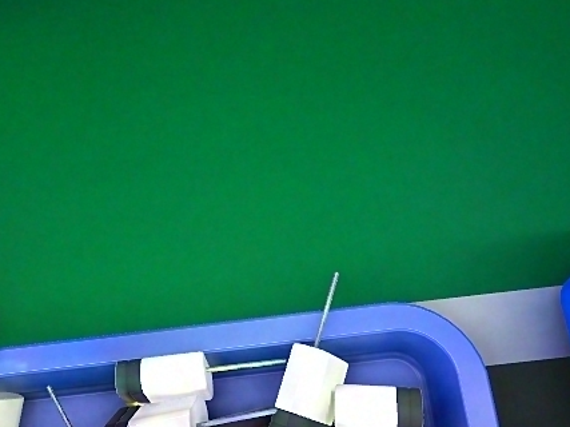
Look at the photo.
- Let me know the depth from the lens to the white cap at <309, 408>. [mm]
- around 341 millimetres
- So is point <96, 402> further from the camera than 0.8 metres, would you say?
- no
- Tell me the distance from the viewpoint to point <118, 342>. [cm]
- around 36.2 centimetres
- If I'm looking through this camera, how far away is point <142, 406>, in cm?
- around 36.8 centimetres
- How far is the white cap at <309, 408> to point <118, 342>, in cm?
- around 11.1 centimetres
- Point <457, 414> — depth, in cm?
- around 35.8 centimetres
